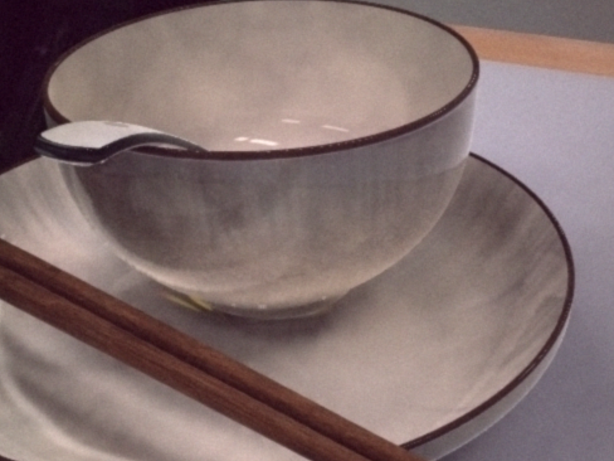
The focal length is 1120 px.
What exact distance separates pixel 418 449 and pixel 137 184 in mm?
91

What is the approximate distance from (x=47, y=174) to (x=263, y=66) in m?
0.078

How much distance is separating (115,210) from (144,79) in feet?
0.272

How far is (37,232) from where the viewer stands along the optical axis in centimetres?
34.9

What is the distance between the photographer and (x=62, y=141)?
0.233m

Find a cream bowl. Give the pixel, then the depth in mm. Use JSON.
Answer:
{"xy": [315, 171], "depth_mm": 258}

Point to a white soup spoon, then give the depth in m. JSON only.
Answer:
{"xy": [106, 142], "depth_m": 0.235}

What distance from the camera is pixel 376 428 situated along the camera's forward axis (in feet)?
0.896

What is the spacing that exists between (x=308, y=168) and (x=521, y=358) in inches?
2.76

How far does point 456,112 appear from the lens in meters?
0.278

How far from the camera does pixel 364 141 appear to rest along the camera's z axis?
0.850 ft

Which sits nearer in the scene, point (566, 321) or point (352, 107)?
point (566, 321)

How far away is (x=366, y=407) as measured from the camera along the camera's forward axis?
0.282 meters

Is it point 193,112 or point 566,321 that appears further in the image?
point 193,112

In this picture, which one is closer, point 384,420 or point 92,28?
point 384,420

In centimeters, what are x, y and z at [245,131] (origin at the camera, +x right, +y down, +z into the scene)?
(-2.0, -3.2, 36.6)

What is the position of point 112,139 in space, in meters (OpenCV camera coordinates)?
(-0.041, -0.019, 0.238)

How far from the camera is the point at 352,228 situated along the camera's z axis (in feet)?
0.889

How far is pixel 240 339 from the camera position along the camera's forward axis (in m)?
0.307
